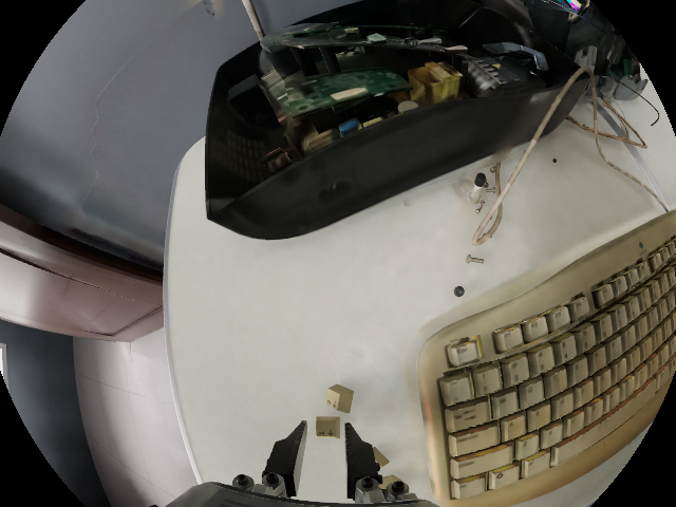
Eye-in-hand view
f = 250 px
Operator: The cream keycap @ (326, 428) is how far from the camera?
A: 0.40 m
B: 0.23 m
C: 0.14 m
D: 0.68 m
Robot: C
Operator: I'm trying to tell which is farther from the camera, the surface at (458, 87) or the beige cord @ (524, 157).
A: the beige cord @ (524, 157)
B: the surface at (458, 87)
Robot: B
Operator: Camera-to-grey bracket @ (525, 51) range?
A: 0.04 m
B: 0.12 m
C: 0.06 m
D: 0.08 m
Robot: B
